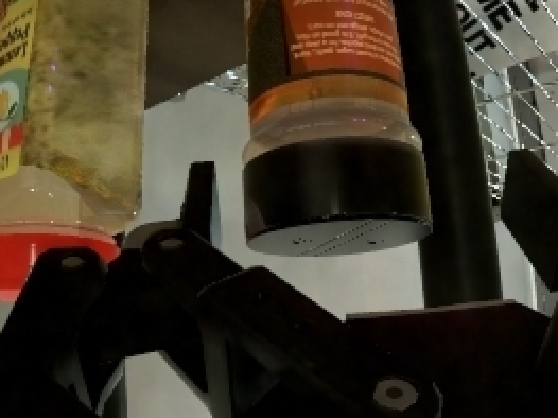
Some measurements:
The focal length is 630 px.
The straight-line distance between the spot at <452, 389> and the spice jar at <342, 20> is 12 cm.
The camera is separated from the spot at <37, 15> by 22 cm.
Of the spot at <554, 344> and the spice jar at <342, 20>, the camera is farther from the spice jar at <342, 20>.
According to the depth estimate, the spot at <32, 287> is 10 cm from the camera.
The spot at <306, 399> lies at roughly 8 cm from the camera.
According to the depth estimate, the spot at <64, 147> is 21 cm from the camera.
